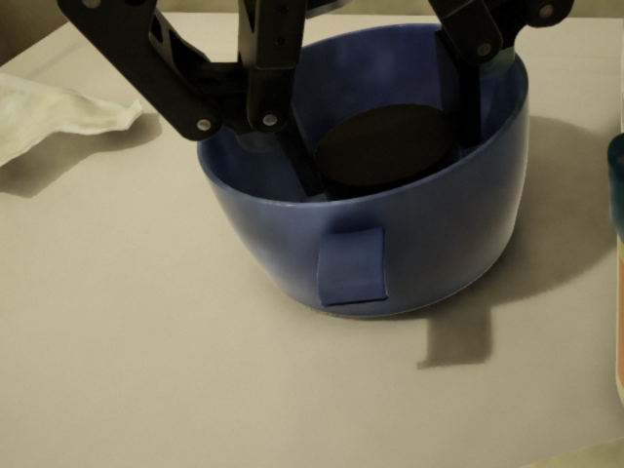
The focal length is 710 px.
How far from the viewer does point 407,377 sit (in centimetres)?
20.4

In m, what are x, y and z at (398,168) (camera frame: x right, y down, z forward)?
(0.027, -0.021, 0.225)

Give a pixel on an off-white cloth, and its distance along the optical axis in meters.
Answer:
(45, 103), 0.363 meters

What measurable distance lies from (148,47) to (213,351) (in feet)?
0.333

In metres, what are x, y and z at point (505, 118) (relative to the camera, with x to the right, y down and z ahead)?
(0.066, -0.040, 0.242)

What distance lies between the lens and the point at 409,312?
0.733 ft

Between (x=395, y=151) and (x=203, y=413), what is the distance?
103mm

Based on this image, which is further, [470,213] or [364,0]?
[364,0]

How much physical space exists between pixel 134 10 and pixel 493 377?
5.31 inches

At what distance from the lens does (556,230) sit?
0.770ft

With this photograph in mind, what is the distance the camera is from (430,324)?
0.217 meters

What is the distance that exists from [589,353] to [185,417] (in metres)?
0.118

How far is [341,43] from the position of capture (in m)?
0.265

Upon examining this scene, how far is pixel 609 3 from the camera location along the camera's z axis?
1.413ft

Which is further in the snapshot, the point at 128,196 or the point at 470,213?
the point at 128,196

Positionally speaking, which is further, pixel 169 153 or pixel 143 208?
pixel 169 153

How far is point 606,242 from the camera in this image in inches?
8.87

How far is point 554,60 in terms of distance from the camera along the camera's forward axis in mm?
313
